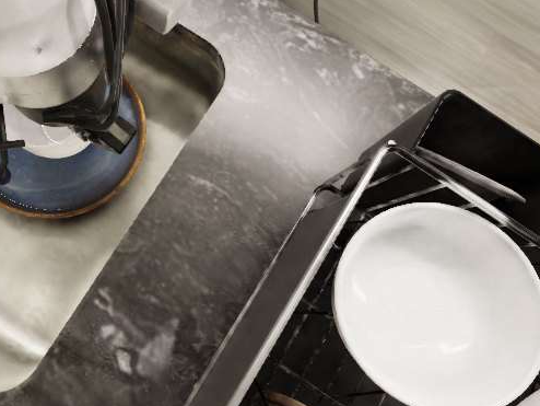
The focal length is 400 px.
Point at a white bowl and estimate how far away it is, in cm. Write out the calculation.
Location: (433, 336)
Edge pixels: (372, 379), (511, 239)
Span in the image = sqrt((511 - 372)^2 + (379 - 239)^2) = 197 px
Physical span: about 11.6 cm
Distance = focal length * physical span / span in the image = 400 * 11.6 / 197 = 23.6 cm
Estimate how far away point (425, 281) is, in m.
0.27
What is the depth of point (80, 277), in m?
0.48
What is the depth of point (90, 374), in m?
0.34
